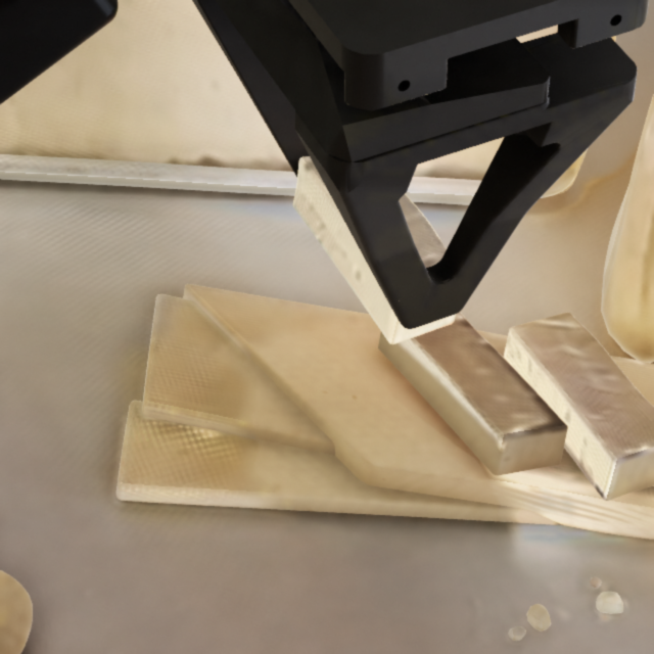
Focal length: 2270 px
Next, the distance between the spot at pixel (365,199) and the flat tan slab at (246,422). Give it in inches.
approximately 4.1 in
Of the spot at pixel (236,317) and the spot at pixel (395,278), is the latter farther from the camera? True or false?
false
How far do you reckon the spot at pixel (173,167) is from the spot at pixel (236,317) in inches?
approximately 2.2 in
